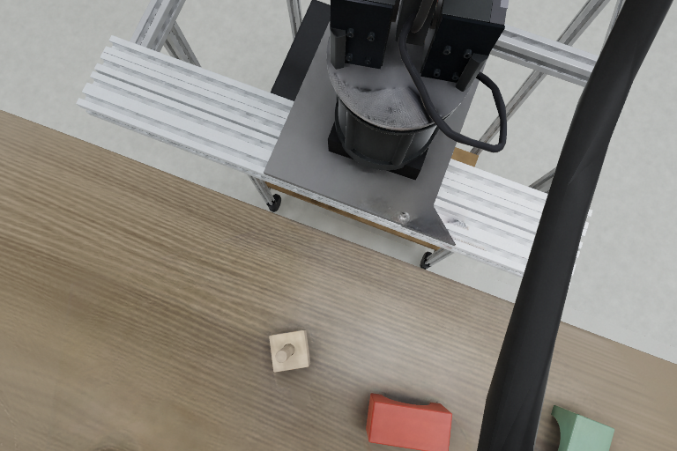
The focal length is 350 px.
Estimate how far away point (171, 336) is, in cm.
30.2
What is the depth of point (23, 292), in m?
0.307
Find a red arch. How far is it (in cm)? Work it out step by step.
Pixel: (431, 420)
Opposite edges: (367, 417), (450, 430)
Span in pixels = sqrt((450 - 367)^2 + (430 - 417)^2) = 84 px
Actual span ≈ 6.3 cm
Depth = focal length * actual span / span in pixels = 350 * 6.3 / 84 = 26.2 cm
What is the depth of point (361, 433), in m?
0.292
